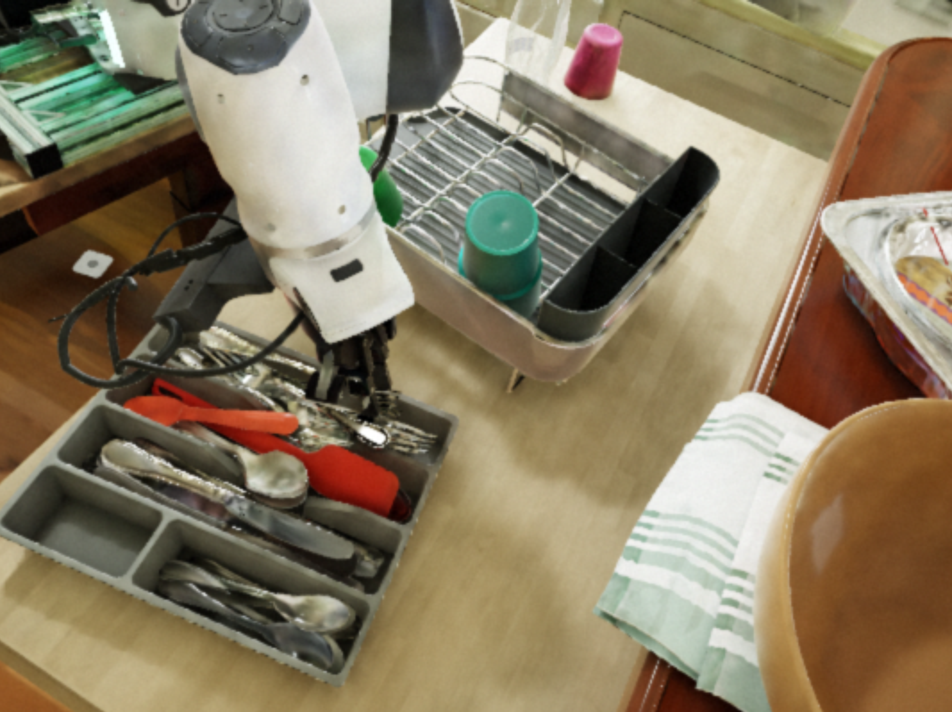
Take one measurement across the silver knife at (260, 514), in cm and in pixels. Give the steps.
Actual size ≈ 23.8 cm
Edges: (103, 447), (352, 554)
Apparent size = sqrt((352 - 103)^2 + (554 - 447)^2) = 271 px
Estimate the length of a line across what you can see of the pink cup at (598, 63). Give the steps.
Actual size ≈ 6.7 cm
Edges: (573, 52), (616, 71)
Apparent size = sqrt((616 - 573)^2 + (71 - 52)^2) = 47 px
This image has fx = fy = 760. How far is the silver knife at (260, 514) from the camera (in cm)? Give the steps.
Distance = focal length * actual size / apparent size = 760 * 23.8 / 271 = 66.7 cm
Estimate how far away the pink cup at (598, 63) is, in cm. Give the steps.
Distance = focal length * actual size / apparent size = 760 * 6.7 / 47 = 108.3 cm
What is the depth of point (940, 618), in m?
0.52
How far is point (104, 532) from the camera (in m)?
0.65
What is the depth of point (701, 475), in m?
0.59
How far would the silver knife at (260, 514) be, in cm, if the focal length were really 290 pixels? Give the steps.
Distance = focal length * actual size / apparent size = 290 * 23.8 / 271 = 25.5 cm
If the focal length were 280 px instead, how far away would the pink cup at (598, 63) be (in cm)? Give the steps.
Distance = focal length * actual size / apparent size = 280 * 6.7 / 47 = 39.9 cm
